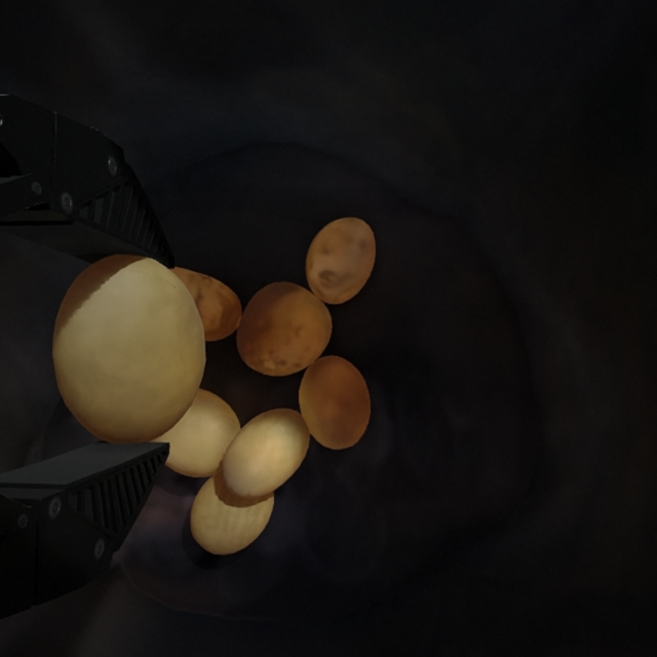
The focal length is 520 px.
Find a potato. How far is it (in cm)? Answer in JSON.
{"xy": [104, 374], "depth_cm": 17.1}
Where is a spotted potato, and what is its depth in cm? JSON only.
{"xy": [336, 274], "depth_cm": 28.6}
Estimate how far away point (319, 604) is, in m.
0.30
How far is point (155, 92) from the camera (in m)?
0.26
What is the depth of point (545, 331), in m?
0.27
